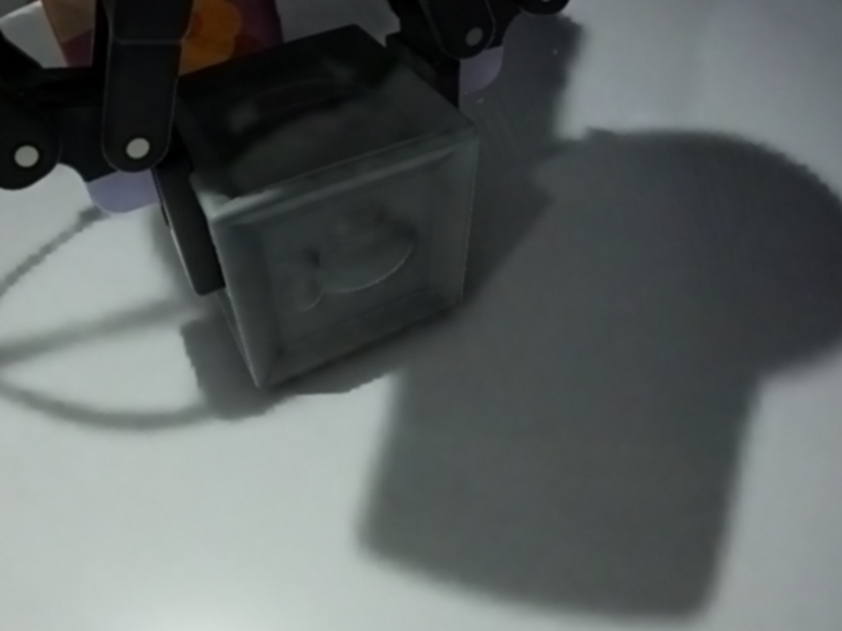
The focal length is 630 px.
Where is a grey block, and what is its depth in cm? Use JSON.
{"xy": [339, 162], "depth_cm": 11.5}
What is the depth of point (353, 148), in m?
0.118
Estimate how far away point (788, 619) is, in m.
0.093
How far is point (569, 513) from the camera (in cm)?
11.8
